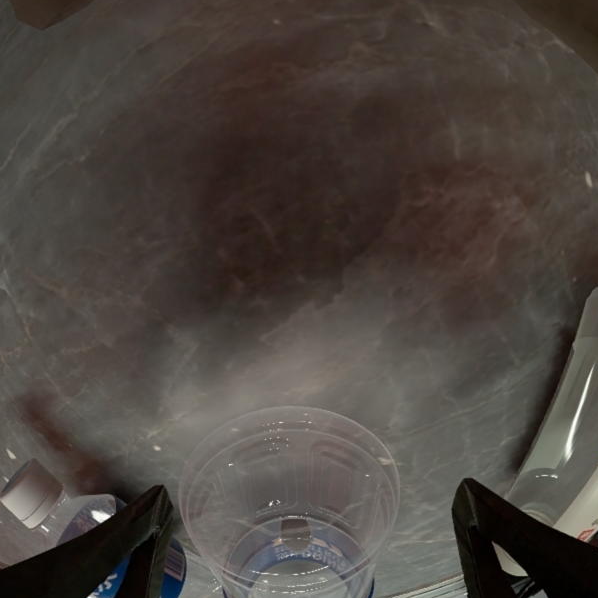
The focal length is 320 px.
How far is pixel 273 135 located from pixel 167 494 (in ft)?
0.37

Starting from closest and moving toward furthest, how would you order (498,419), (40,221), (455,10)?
(455,10), (40,221), (498,419)

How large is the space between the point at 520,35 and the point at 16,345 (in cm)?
23.1

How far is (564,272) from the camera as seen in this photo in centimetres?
9.1

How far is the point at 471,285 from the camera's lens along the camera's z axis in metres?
0.09

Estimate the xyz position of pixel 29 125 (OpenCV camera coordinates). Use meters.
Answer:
(-0.097, -0.063, 0.074)

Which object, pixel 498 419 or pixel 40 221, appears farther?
pixel 498 419

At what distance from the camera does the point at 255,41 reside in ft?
0.23

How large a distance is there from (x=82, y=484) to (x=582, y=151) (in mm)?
278

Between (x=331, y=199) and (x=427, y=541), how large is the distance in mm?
192

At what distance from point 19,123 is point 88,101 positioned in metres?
0.04

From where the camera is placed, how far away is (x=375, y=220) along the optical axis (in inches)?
3.43

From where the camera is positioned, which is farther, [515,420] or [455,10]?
[515,420]

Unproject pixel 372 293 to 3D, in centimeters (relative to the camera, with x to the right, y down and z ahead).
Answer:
(2.2, -0.2, 9.4)

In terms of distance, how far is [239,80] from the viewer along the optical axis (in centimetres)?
7.4

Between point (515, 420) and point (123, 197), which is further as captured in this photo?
point (515, 420)

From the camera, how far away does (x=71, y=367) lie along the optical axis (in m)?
0.10

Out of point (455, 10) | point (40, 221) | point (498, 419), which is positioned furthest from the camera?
point (498, 419)

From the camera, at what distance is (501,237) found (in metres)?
0.09

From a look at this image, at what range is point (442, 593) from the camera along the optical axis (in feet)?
0.59

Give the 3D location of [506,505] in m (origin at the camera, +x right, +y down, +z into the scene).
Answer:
(0.056, 0.055, 0.060)

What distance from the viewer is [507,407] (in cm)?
10.9
